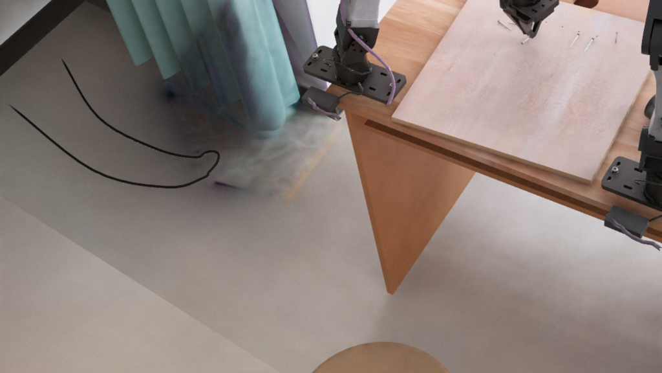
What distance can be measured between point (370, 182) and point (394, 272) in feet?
1.188

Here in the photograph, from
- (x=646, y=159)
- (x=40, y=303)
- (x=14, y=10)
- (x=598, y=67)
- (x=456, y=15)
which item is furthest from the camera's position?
(x=14, y=10)

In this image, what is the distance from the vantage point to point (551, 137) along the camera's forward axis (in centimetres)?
203.0

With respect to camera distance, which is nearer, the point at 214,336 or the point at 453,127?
the point at 453,127

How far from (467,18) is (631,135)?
0.419 m

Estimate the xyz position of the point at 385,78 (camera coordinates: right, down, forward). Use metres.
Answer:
(0.102, -0.201, 2.144)

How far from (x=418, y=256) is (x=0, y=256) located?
110.4cm

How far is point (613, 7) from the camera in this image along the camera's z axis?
221.6 centimetres

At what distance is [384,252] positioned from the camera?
8.572 ft

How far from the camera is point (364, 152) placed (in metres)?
2.345

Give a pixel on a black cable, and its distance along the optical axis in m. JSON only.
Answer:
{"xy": [151, 185], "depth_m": 3.076}

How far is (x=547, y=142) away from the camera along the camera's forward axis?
2.025m

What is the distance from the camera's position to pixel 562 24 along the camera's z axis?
2192 millimetres

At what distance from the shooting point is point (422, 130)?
2.104m

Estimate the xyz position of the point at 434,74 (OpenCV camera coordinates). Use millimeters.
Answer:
(195, -212, 2170)

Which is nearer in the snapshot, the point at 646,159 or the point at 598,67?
the point at 646,159

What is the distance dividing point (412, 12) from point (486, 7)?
14.9cm

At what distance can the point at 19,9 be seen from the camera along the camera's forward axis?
3416 mm
